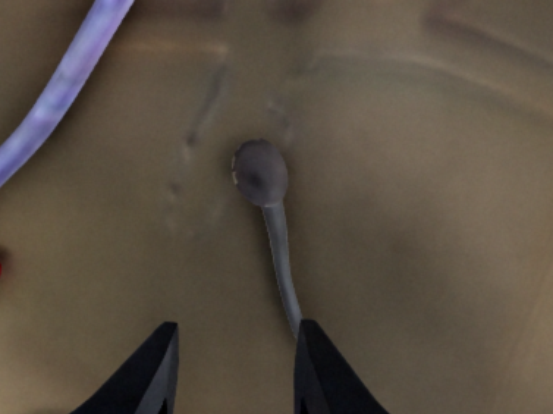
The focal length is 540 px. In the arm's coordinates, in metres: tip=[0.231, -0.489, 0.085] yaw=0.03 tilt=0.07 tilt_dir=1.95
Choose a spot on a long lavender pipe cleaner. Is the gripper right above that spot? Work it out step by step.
Long lavender pipe cleaner: at (101, 15)
Spot straight below the gripper: (246, 260)
Error right in the image ≈ -0.032 m
Error up in the image ≈ 0.059 m
Image right, in the arm's axes = (cos(yaw), sin(yaw)) = (cos(0.03), sin(0.03)) = (1.000, 0.030)
Image up, in the arm's axes = (-sin(yaw), cos(yaw)) = (-0.030, 1.000)
Move = error right × image right + error up × image up = -0.032 × (1.000, 0.030) + 0.059 × (-0.030, 1.000) = (-0.034, 0.058) m
Target = tip + move = (0.231, -0.489) + (-0.034, 0.058) = (0.197, -0.431) m
Length of the move = √((-0.034)² + 0.058²) = 0.067 m
Lined up (within 0.02 m)? 0.067 ≥ 0.02, so no
